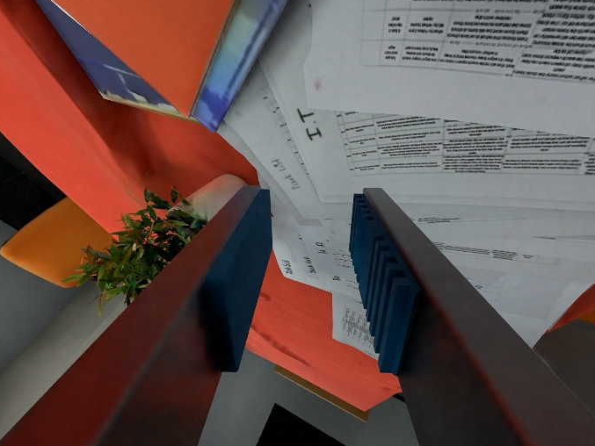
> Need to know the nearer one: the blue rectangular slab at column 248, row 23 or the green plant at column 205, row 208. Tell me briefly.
The blue rectangular slab is closer.
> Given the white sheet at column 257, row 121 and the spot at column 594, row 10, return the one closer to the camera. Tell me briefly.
The spot at column 594, row 10 is closer to the camera.
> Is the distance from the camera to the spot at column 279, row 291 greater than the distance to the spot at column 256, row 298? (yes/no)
yes
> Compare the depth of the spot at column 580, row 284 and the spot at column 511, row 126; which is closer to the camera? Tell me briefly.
The spot at column 511, row 126, I think.
